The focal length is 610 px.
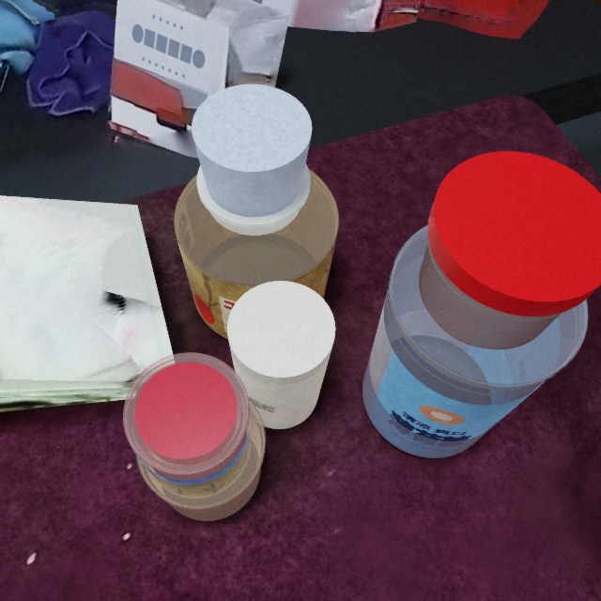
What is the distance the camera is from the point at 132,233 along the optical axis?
473 millimetres

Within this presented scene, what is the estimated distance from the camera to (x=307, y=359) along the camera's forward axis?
0.368 meters

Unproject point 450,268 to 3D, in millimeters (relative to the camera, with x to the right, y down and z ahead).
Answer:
(67, -14, 274)

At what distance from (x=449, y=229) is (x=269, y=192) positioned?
14.2cm

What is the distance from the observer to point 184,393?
1.084 ft

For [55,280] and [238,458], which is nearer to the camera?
[238,458]

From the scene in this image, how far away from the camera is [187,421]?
32.3 cm

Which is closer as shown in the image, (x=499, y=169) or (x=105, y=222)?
(x=499, y=169)

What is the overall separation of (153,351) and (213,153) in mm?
139

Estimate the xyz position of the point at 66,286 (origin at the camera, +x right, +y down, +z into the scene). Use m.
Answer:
(-0.168, -0.010, 0.439)

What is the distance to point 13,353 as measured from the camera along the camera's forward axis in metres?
0.412

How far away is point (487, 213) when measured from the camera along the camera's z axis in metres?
0.281

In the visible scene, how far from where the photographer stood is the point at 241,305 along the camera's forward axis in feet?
1.260

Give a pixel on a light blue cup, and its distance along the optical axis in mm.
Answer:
[273, 144], 371 mm

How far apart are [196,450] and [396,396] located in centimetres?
13.6

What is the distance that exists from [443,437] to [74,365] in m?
0.248

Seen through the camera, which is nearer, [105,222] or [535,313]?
[535,313]

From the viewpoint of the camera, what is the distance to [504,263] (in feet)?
0.878
